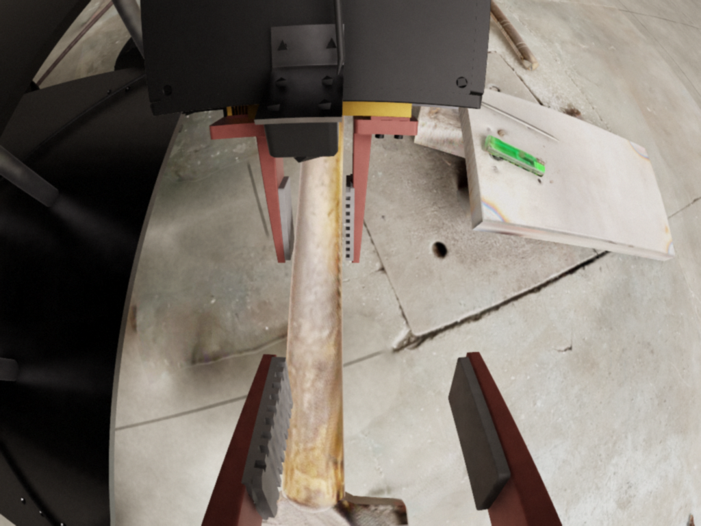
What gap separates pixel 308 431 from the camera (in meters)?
0.143

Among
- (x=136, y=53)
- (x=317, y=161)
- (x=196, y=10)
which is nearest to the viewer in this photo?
(x=196, y=10)

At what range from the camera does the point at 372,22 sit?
0.362ft

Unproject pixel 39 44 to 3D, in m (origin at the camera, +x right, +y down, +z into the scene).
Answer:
(-0.183, -0.128, 0.123)

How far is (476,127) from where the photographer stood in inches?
15.17

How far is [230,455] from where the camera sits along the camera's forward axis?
0.066m

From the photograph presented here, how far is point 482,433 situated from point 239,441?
0.183 feet

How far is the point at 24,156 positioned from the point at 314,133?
46.1cm

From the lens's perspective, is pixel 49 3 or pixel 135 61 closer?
pixel 49 3

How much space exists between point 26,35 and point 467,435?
319 millimetres

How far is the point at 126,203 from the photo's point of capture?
28.1 centimetres

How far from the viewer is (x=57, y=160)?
299 millimetres

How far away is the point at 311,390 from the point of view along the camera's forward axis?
149 millimetres

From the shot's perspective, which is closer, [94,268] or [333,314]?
[333,314]

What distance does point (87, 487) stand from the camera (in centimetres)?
20.6

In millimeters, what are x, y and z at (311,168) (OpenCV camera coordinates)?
(-21, -51, 184)

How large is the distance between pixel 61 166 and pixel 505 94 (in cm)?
56.0
